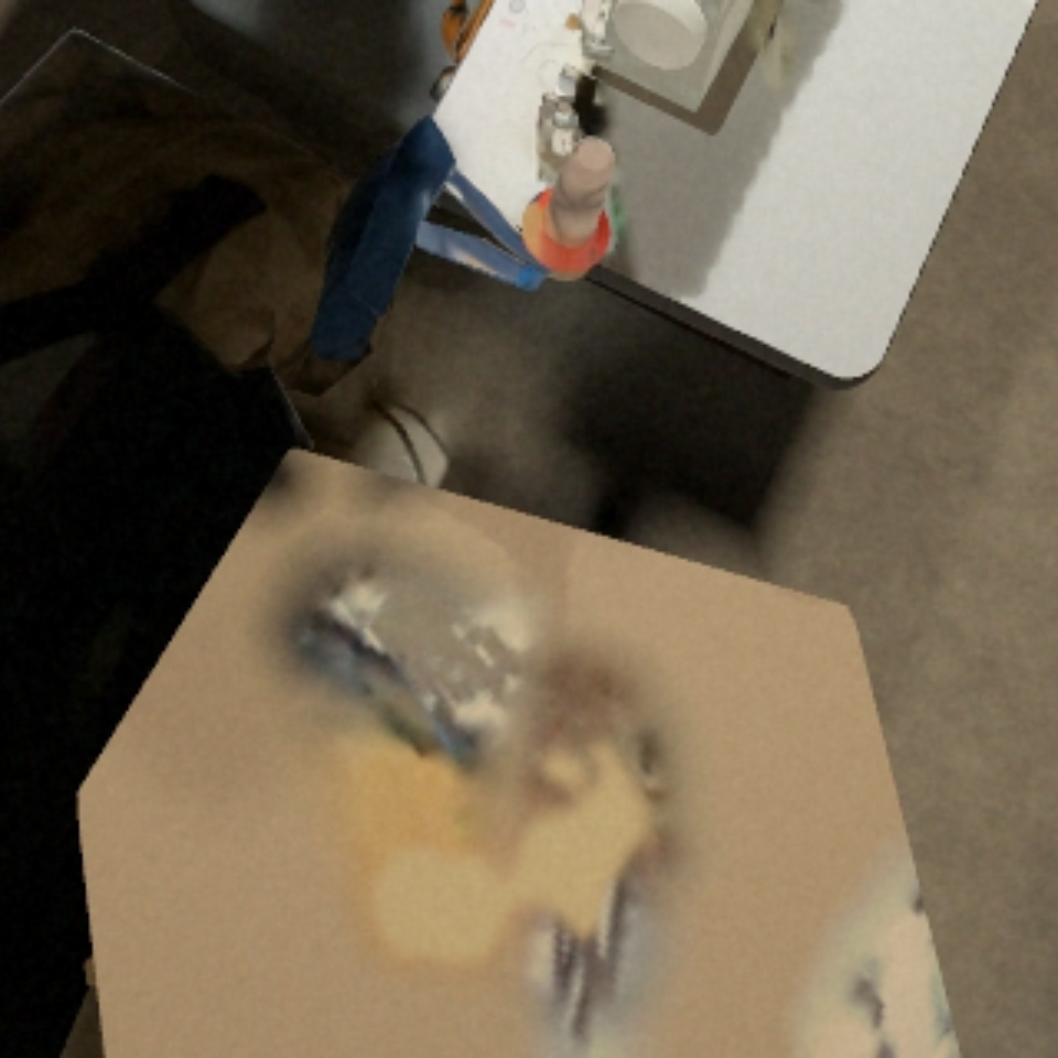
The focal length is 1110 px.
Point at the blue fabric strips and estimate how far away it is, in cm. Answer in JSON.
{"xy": [464, 252], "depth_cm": 105.0}
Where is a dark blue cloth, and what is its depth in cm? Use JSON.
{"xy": [411, 166], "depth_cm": 107.0}
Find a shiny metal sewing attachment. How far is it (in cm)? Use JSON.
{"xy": [563, 97], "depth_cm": 109.2}
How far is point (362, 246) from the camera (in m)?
1.077
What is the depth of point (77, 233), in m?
1.424
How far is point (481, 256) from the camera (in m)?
1.050
